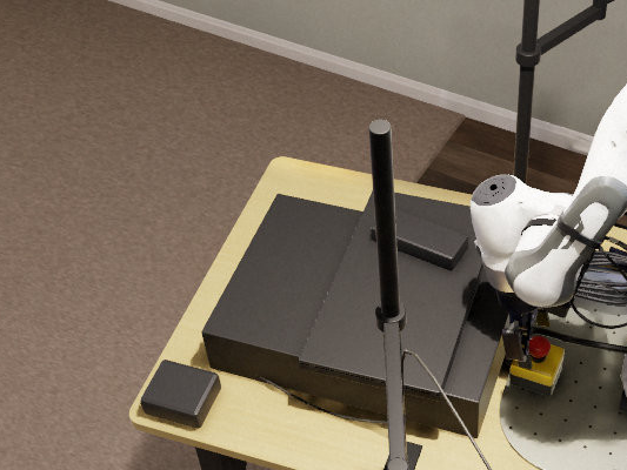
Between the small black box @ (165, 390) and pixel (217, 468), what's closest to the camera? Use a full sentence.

Looking at the small black box @ (165, 390) and pixel (217, 468), what sits nearer the lens is the small black box @ (165, 390).

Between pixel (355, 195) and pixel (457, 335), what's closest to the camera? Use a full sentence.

Looking at pixel (355, 195) and pixel (457, 335), what sits nearer the lens is pixel (457, 335).

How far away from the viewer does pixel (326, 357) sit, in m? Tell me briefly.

Pixel (326, 357) lies at roughly 1.84 m from the camera.

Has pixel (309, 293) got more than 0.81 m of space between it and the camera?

yes

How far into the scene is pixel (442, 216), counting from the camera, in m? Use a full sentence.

Seen from the camera, pixel (442, 216) lies at a depth of 2.03 m.

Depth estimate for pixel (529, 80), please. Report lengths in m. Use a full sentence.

As far as I can tell, pixel (529, 80) is 1.97 m from the camera.

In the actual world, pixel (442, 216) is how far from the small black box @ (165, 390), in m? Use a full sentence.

The 3D distance between pixel (442, 216) and the small black box @ (165, 390) comes to 0.57 m.

